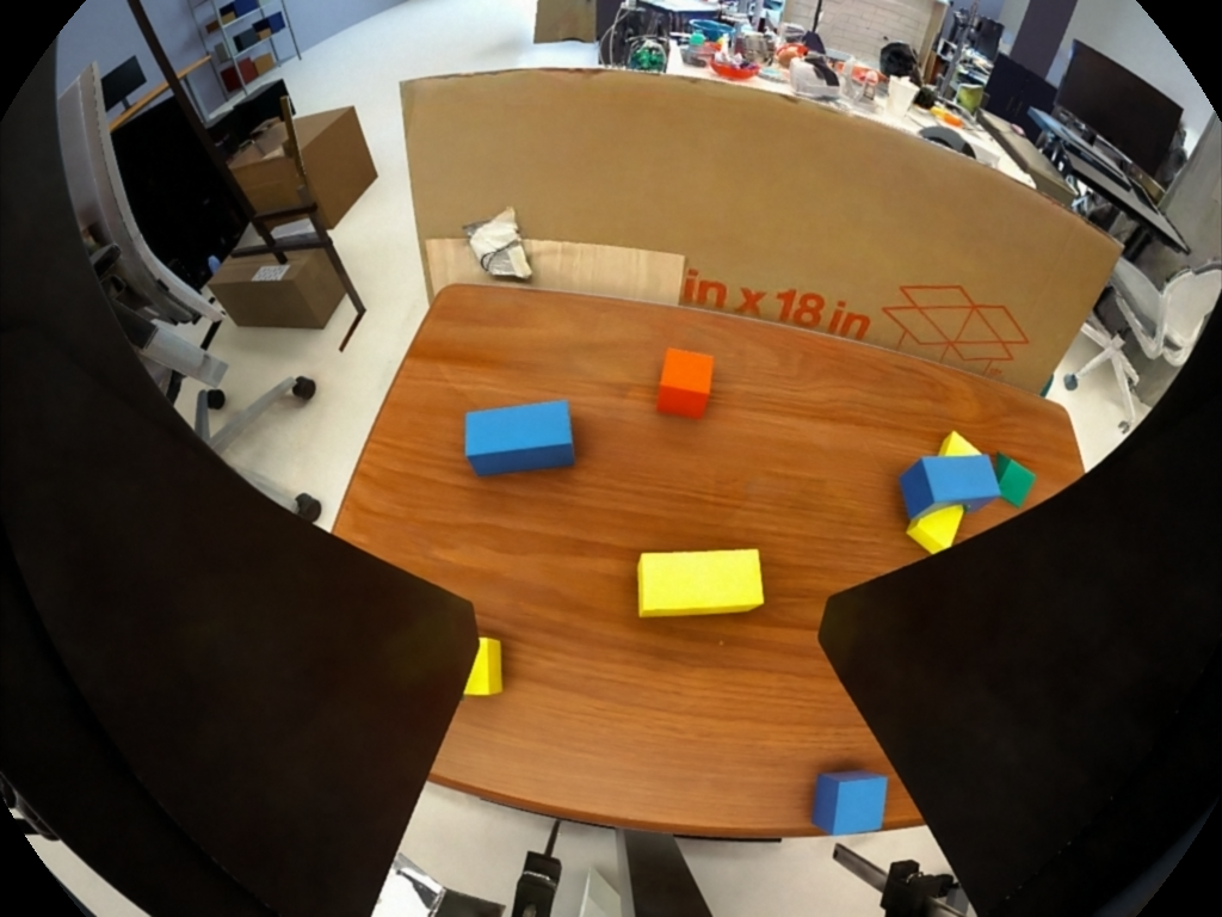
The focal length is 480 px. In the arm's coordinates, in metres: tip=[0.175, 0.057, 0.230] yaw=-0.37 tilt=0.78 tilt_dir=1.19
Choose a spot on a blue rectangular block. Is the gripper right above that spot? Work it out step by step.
Blue rectangular block: pixel (528, 430)
Where the gripper would land: (625, 661)
Error right in the picture ~ -0.053 m
Error up in the picture ~ 0.121 m
Picture right, in the arm's axes = (cos(yaw), sin(yaw)) = (cos(-0.37), sin(-0.37)) = (0.932, -0.362)
Picture up, in the arm's axes = (-sin(yaw), cos(yaw)) = (0.362, 0.932)
Move = error right * picture right + error up * picture up = -0.053 * (0.932, -0.362) + 0.121 * (0.362, 0.932) = (-0.006, 0.132) m
Goal = tip + move = (0.175, 0.057) + (-0.006, 0.132) = (0.169, 0.189) m
Distance to move = sqrt((-0.006)**2 + 0.132**2) = 0.132 m
Lined up (within 0.02 m)? 0.132 >= 0.02, so no
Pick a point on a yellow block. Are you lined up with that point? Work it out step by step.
Yellow block: pixel (714, 590)
Where the gripper would land: (625, 661)
Error right in the picture ~ 0.042 m
Error up in the picture ~ 0.031 m
Picture right, in the arm's axes = (cos(yaw), sin(yaw)) = (cos(-0.37), sin(-0.37)) = (0.932, -0.362)
Picture up, in the arm's axes = (-sin(yaw), cos(yaw)) = (0.362, 0.932)
Move = error right * picture right + error up * picture up = 0.042 * (0.932, -0.362) + 0.031 * (0.362, 0.932) = (0.050, 0.014) m
Goal = tip + move = (0.175, 0.057) + (0.050, 0.014) = (0.225, 0.071) m
Distance to move = sqrt(0.050**2 + 0.014**2) = 0.052 m
Lined up (within 0.02 m)? 0.052 >= 0.02, so no
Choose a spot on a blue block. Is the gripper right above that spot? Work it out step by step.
Blue block: pixel (858, 791)
Where the gripper would land: (625, 661)
Error right in the picture ~ 0.113 m
Error up in the picture ~ -0.079 m
Picture right, in the arm's axes = (cos(yaw), sin(yaw)) = (cos(-0.37), sin(-0.37)) = (0.932, -0.362)
Picture up, in the arm's axes = (-sin(yaw), cos(yaw)) = (0.362, 0.932)
Move = error right * picture right + error up * picture up = 0.113 * (0.932, -0.362) + (-0.079) * (0.362, 0.932) = (0.077, -0.115) m
Goal = tip + move = (0.175, 0.057) + (0.077, -0.115) = (0.252, -0.058) m
Distance to move = sqrt(0.077**2 + (-0.115)**2) = 0.138 m
Lined up (within 0.02 m)? 0.138 >= 0.02, so no
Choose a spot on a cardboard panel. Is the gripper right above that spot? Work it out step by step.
Cardboard panel: pixel (1018, 265)
Where the gripper would land: (625, 661)
Error right in the picture ~ 0.318 m
Error up in the picture ~ 0.245 m
Picture right, in the arm's axes = (cos(yaw), sin(yaw)) = (cos(-0.37), sin(-0.37)) = (0.932, -0.362)
Picture up, in the arm's axes = (-sin(yaw), cos(yaw)) = (0.362, 0.932)
Move = error right * picture right + error up * picture up = 0.318 * (0.932, -0.362) + 0.245 * (0.362, 0.932) = (0.385, 0.113) m
Goal = tip + move = (0.175, 0.057) + (0.385, 0.113) = (0.560, 0.170) m
Distance to move = sqrt(0.385**2 + 0.113**2) = 0.401 m
Lined up (within 0.02 m)? 0.401 >= 0.02, so no
